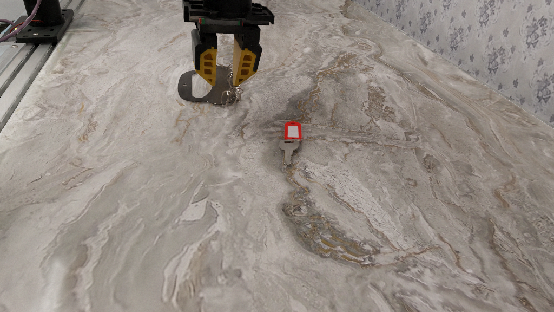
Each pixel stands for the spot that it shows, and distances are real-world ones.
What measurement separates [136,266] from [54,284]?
0.196 feet

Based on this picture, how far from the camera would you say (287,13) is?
102.1 centimetres

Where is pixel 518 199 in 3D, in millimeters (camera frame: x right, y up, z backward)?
(254, -45, -430)

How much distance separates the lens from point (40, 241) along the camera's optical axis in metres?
0.350

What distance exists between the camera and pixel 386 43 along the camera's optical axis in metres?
0.852

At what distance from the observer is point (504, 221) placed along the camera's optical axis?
399mm

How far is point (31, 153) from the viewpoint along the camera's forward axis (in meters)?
0.460

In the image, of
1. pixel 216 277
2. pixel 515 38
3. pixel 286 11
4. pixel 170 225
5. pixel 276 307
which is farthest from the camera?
pixel 286 11

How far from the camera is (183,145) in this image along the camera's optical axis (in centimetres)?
48.8

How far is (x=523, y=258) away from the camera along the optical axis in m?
0.359

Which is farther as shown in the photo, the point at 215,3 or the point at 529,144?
the point at 529,144

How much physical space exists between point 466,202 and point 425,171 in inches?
2.30

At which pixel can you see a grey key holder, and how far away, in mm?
(222, 91), 609 mm

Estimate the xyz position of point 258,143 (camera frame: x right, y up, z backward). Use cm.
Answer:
(-2.3, 1.6, -50.0)

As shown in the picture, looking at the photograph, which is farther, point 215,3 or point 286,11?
point 286,11

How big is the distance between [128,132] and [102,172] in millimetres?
85

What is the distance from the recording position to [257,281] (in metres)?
0.325

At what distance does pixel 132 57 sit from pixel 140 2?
40.4 centimetres
